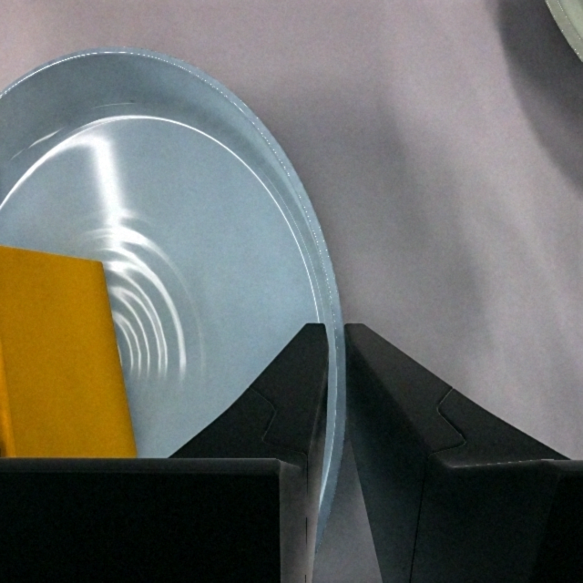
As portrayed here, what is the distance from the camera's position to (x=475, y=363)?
12.6cm

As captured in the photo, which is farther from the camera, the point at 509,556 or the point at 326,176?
the point at 326,176

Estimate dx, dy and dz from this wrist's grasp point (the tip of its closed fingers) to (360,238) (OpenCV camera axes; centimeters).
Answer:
(1.1, -2.7, 3.4)

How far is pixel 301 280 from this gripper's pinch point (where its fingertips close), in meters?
0.025

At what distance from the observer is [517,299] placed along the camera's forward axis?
123mm

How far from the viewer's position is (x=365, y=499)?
0.088 meters

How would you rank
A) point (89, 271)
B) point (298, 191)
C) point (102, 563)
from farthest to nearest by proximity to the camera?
point (89, 271), point (298, 191), point (102, 563)

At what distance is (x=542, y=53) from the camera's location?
0.126 m

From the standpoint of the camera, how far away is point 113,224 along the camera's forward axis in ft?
0.535

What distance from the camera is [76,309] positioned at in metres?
0.149

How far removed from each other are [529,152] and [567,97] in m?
0.015

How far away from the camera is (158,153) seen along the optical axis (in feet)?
0.513

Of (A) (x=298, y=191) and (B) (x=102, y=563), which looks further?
(A) (x=298, y=191)

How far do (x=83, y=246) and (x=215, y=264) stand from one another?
5.5 cm

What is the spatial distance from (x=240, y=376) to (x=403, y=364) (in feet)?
0.204

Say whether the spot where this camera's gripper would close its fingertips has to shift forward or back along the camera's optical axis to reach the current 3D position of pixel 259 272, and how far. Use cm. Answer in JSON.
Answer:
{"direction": "forward", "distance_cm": 2.6}

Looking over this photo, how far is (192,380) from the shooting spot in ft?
0.471

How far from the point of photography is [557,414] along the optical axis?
116 mm

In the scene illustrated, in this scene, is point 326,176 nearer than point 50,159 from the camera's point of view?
Yes

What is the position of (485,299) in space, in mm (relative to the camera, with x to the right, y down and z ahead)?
(48, 2, 126)

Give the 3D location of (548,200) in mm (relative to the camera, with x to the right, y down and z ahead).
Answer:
(61, -21, 122)

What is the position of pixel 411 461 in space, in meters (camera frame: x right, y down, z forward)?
(0.015, 0.021, 0.064)

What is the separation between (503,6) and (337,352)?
0.100m

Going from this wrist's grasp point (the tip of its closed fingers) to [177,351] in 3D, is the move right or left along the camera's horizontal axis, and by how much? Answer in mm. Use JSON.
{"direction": "left", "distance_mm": 41}

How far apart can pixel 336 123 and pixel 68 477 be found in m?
0.136

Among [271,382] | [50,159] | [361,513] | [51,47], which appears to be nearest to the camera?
[271,382]

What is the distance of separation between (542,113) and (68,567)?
0.132 m
